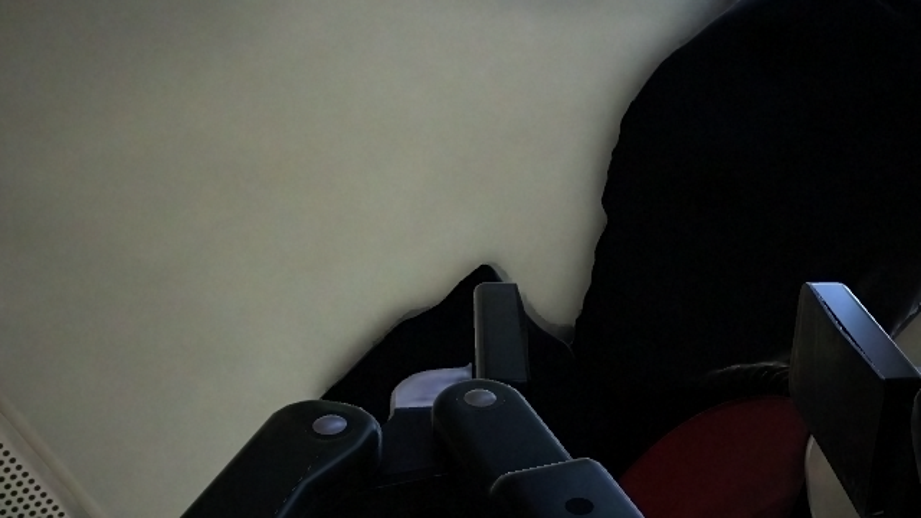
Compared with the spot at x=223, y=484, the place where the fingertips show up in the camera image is higher.
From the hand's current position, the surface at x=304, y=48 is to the left.
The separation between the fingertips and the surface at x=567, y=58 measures 19 cm.
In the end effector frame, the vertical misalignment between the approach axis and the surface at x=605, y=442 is 13 cm down.
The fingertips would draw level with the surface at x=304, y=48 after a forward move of 14 cm.
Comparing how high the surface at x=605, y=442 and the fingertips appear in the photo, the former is lower.
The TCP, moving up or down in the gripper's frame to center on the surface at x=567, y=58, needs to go 1 cm up.
